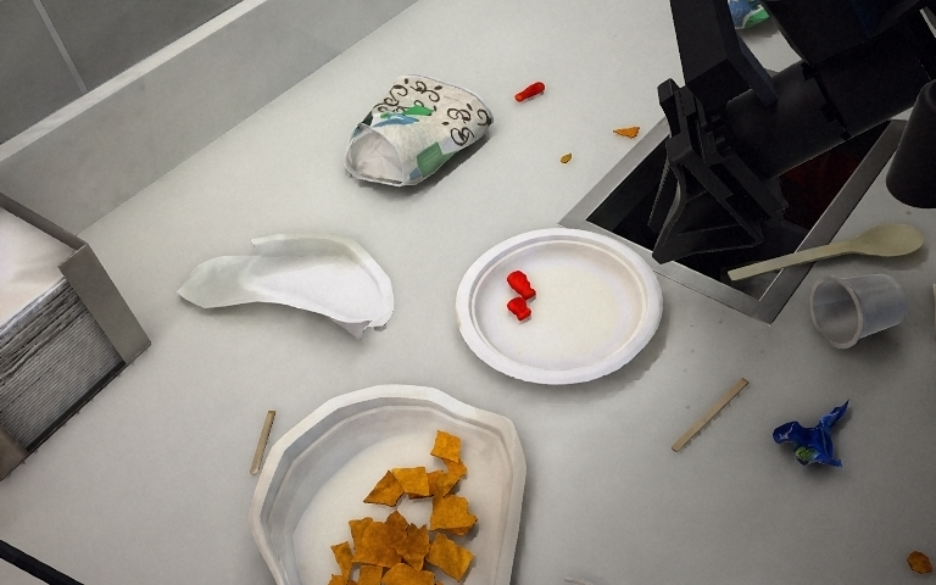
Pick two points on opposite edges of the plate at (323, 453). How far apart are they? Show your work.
Physical span ≈ 16.4 cm
Opposite edges: (257, 484), (525, 484)
Span in pixels = 525 - 257 = 268 px
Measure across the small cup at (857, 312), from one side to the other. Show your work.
Physical span ≈ 4.4 cm
Opposite edges: (857, 276), (858, 339)
Span in pixels = √((858 - 857)² + (339 - 276)²) = 63 px
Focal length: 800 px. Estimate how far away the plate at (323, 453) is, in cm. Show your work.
Distance from the camera = focal length × physical span / span in pixels = 800 × 16.4 / 268 = 49.0 cm
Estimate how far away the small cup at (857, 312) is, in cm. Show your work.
Distance from the camera = focal length × physical span / span in pixels = 800 × 4.4 / 63 = 55.9 cm
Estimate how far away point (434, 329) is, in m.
0.606
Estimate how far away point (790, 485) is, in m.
0.495
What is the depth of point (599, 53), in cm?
82.7
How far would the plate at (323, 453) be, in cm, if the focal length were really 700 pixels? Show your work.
Distance from the camera = focal length × physical span / span in pixels = 700 × 16.4 / 268 = 42.8 cm
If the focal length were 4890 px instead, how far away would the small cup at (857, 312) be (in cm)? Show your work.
Distance from the camera = focal length × physical span / span in pixels = 4890 × 4.4 / 63 = 341.5 cm
